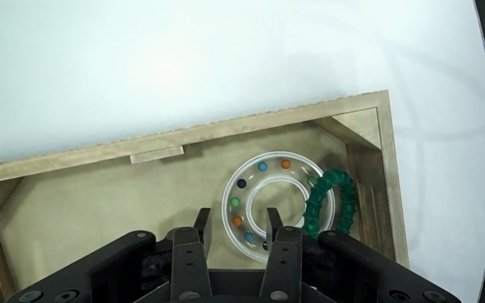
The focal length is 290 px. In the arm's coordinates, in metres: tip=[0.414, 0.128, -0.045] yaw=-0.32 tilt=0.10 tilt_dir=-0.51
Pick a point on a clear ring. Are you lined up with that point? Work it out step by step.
Clear ring: at (231, 205)
Spot straight below the gripper: (236, 218)
Gap right in the picture ≈ -0.003 m
Gap up in the picture ≈ 0.009 m
Picture right, in the arm's axes = (cos(yaw), sin(yaw)) = (cos(-0.32), sin(-0.32)) = (0.949, -0.315)
Picture up, in the arm's axes = (-sin(yaw), cos(yaw)) = (0.315, 0.949)
Move = gap right × picture right + gap up × picture up = -0.003 × (0.949, -0.315) + 0.009 × (0.315, 0.949) = (0.000, 0.009) m
Goal = tip + move = (0.414, 0.128) + (0.000, 0.009) = (0.414, 0.137) m
Length of the move = √(0.000² + 0.009²) = 0.009 m
Lined up (within 0.02 m)? 0.009 < 0.02, so yes
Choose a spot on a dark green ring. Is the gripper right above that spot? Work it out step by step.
Dark green ring: at (333, 175)
Spot straight below the gripper: (236, 218)
Gap right in the picture ≈ 0.066 m
Gap up in the picture ≈ 0.030 m
Picture right, in the arm's axes = (cos(yaw), sin(yaw)) = (cos(-0.32), sin(-0.32)) = (0.949, -0.315)
Picture up, in the arm's axes = (-sin(yaw), cos(yaw)) = (0.315, 0.949)
Move = gap right × picture right + gap up × picture up = 0.066 × (0.949, -0.315) + 0.030 × (0.315, 0.949) = (0.072, 0.008) m
Goal = tip + move = (0.414, 0.128) + (0.072, 0.008) = (0.486, 0.136) m
Length of the move = √(0.072² + 0.008²) = 0.072 m
Lined up (within 0.02 m)? 0.072 ≥ 0.02, so no
